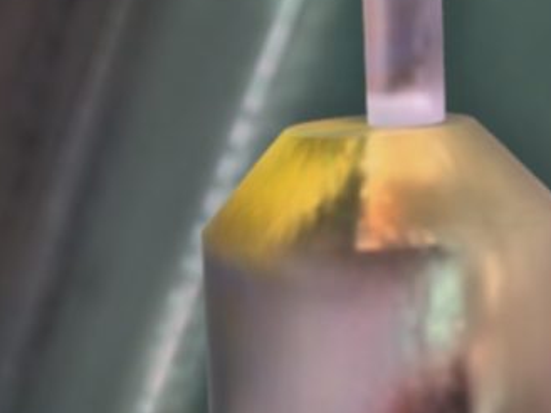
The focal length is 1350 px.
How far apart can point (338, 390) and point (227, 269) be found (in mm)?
10

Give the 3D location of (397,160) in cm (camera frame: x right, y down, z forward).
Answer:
(0.7, -0.3, 8.2)

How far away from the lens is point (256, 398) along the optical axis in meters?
0.083

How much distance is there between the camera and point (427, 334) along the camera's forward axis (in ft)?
0.259

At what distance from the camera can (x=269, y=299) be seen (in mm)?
81

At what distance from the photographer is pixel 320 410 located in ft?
0.264

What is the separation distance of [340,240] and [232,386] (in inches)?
0.50

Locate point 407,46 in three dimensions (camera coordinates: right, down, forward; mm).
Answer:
(8, -10, 86)

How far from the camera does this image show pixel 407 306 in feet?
0.258

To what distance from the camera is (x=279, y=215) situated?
82 millimetres

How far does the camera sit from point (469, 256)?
0.079 metres

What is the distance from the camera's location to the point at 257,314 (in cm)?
8.2

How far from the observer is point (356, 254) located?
0.257 feet

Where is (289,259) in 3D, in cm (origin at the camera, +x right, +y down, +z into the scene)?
(0.1, 0.3, 8.0)

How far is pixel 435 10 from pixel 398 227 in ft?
0.052
